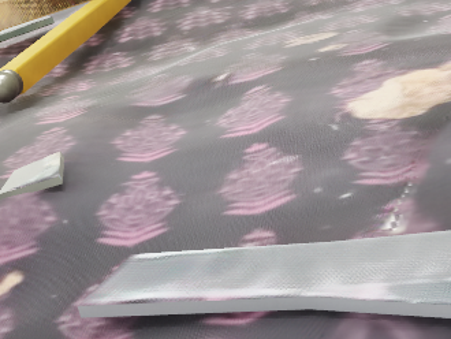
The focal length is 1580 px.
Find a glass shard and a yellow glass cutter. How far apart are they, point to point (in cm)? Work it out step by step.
Glass shard: pixel (53, 166), depth ≈ 42.4 cm
Yellow glass cutter: pixel (37, 53), depth ≈ 54.1 cm
Offset in the image plane ≈ 5.0 cm
Depth offset = 54.1 − 42.4 = 11.7 cm
Total distance = √(offset in the image plane² + depth offset²) = √(5.0² + 11.7²) = 12.7 cm
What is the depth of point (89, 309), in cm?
33.0
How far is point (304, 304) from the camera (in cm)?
31.0
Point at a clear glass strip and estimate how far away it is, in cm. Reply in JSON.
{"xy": [371, 282], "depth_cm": 30.9}
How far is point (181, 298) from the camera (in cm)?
32.2
